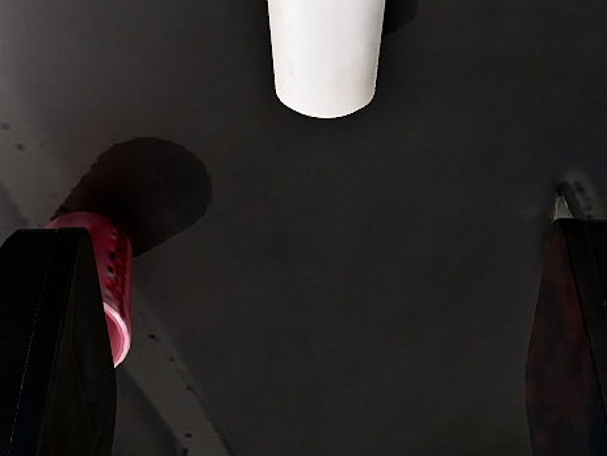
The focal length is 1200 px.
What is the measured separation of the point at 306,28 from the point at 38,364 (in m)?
0.069

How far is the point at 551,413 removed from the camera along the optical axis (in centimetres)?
9.2

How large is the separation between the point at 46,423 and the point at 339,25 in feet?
0.240

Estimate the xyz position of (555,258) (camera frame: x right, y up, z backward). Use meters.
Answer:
(0.019, -0.002, -0.091)

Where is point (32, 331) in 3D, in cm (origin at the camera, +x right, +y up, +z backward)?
(-1.9, -0.7, -8.2)

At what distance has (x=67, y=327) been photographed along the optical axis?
8.4 cm

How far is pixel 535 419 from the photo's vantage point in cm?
9.9

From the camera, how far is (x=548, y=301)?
94mm

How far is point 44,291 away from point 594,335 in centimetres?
3.8

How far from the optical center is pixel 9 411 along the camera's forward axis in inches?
3.03

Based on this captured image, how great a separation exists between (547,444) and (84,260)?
0.126ft

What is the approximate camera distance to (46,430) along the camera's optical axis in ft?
0.251

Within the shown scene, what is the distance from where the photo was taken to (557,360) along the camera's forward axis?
0.295 feet

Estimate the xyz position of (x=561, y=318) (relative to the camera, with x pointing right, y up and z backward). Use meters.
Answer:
(0.019, -0.007, -0.088)

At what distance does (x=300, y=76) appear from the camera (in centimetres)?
14.3

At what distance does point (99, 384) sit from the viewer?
0.315 ft
